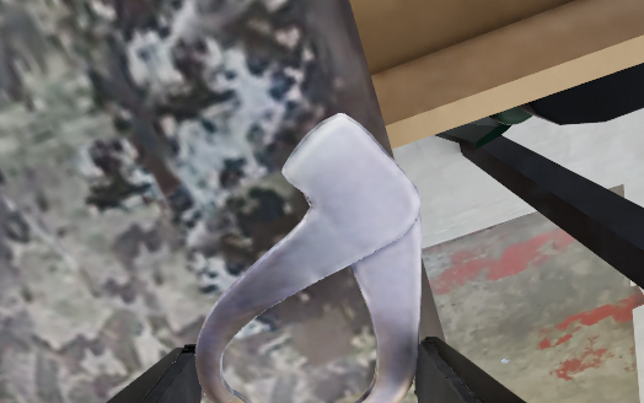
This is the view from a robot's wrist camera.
In the real scene, the spot at (618, 183) and the spot at (117, 155) are separated by 128.0 centimetres, point to point.
The depth of the spot at (561, 382) is 135.9 centimetres.
Given the spot at (124, 214) and the spot at (618, 183), the farther one from the lens is the spot at (618, 183).
The difference in camera distance, the spot at (499, 318) minus the spot at (440, 10), is 99.6 centimetres.
In camera coordinates, the spot at (117, 155) has a depth of 10.8 centimetres.
